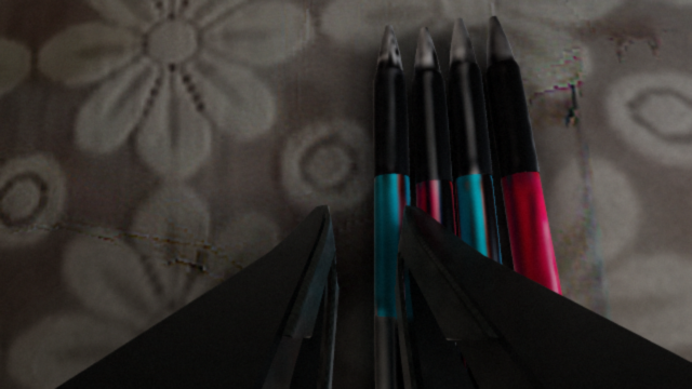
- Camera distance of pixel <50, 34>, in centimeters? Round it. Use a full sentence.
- From the viewpoint of this photo, pixel <50, 34> is 14 centimeters away.
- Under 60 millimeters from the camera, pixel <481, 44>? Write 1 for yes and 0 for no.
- 0
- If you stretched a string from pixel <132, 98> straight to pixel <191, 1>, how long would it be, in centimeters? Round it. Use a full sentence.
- The distance from pixel <132, 98> to pixel <191, 1> is 4 centimeters.
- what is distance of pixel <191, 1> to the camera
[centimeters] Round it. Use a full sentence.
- Pixel <191, 1> lies at roughly 14 centimeters from the camera.
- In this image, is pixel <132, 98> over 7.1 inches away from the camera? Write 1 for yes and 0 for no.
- 0
